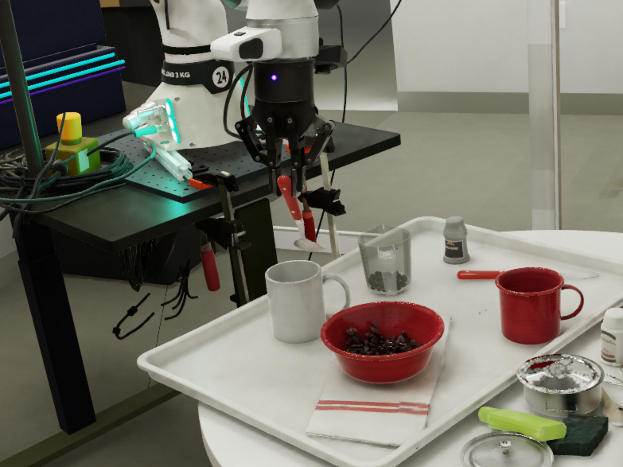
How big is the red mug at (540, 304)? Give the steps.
Physical size ≈ 11.6 cm
Edges: (499, 310), (583, 298)
Size in pixels = √((583 − 499)² + (310 − 298)²) = 85 px
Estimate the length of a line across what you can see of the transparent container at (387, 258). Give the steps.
Physical size ≈ 7.6 cm
Edges: (361, 259), (411, 259)
Size in pixels = 411 − 361 = 50 px
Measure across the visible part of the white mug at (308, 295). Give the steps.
Physical size ≈ 11.9 cm
Edges: (304, 260), (314, 340)
Size in pixels = √((314 − 304)² + (340 − 260)²) = 81 px
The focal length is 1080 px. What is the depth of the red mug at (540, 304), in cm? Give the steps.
Distance from the camera = focal length × physical size ÷ size in pixels = 1080 × 11.6 ÷ 85 = 147.4 cm
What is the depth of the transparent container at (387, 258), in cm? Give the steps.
Distance from the camera = focal length × physical size ÷ size in pixels = 1080 × 7.6 ÷ 50 = 164.2 cm
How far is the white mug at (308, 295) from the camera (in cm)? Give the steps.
Distance from the camera = focal length × physical size ÷ size in pixels = 1080 × 11.9 ÷ 81 = 158.7 cm
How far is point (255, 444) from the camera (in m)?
1.325
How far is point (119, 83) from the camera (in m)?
2.226
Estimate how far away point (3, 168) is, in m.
1.825
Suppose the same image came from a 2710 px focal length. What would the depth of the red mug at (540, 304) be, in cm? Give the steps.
Distance from the camera = focal length × physical size ÷ size in pixels = 2710 × 11.6 ÷ 85 = 369.8 cm
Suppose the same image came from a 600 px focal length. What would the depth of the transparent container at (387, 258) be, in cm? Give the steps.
Distance from the camera = focal length × physical size ÷ size in pixels = 600 × 7.6 ÷ 50 = 91.2 cm
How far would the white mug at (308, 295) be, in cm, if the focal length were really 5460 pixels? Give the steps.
Distance from the camera = focal length × physical size ÷ size in pixels = 5460 × 11.9 ÷ 81 = 802.1 cm
